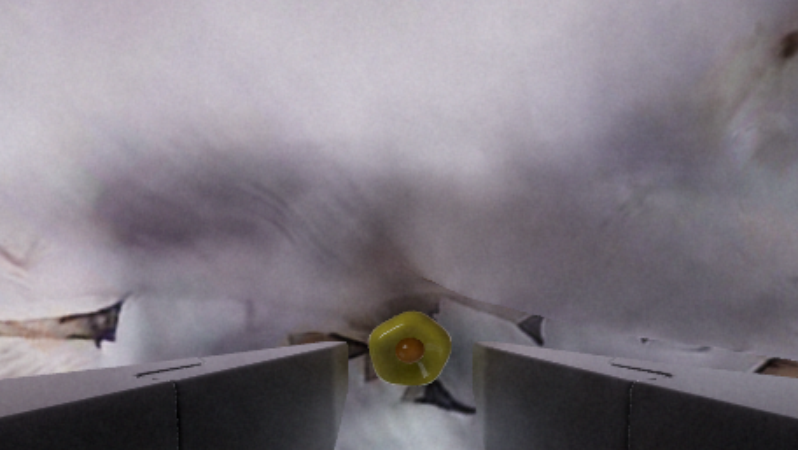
With depth held fixed, what translation aligns the gripper with the point at (378, 202), in centimeters?
Answer:
That's 0.7 centimeters to the left and 3.2 centimeters up.
Along the gripper's forward direction, how far do the fingertips have left to the point at (160, 358), in centimeters?
Answer:
About 0.7 centimeters along the axis.
Operator question: how far should I jog the arm left/right and up/down to center on the point at (268, 179), in centimeters?
Answer:
Needs 3.1 centimeters to the left and 3.7 centimeters up to point at the point at (268, 179).
Which way should the end effector shift to line up with the point at (160, 358), left or right?
Answer:
Hmm, left.
